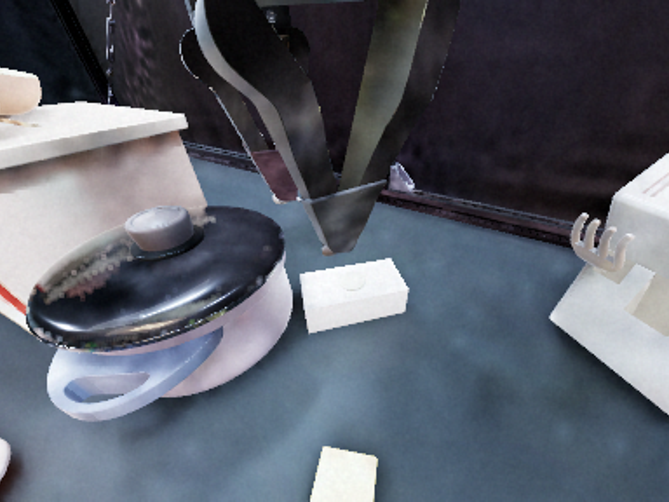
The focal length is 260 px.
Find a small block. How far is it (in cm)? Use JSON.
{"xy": [344, 288], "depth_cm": 17.5}
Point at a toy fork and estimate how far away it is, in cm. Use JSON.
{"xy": [615, 262], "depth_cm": 11.2}
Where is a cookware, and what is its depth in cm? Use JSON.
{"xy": [152, 279], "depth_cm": 11.4}
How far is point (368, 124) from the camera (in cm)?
7.4
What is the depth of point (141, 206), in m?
0.201
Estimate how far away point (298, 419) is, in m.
0.134
